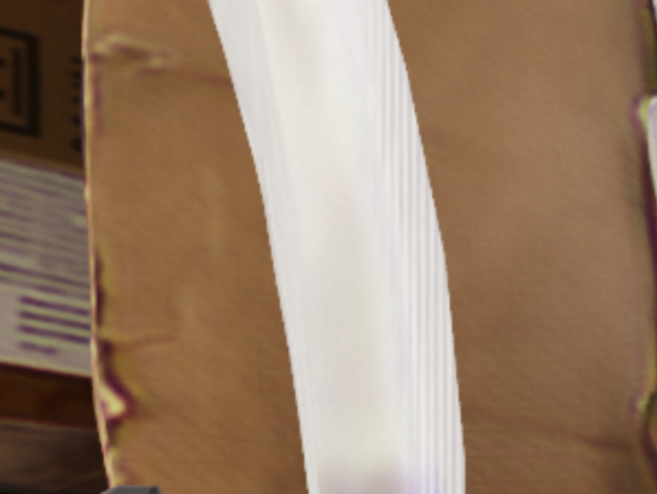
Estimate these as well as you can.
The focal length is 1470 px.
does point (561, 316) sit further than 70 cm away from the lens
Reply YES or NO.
NO
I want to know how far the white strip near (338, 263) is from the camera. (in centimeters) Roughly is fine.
9 cm
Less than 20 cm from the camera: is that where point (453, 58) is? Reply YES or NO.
NO
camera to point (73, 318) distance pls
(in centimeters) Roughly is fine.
62 cm
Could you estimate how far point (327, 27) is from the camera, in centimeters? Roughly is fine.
8 cm
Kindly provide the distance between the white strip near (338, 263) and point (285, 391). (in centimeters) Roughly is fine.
36 cm
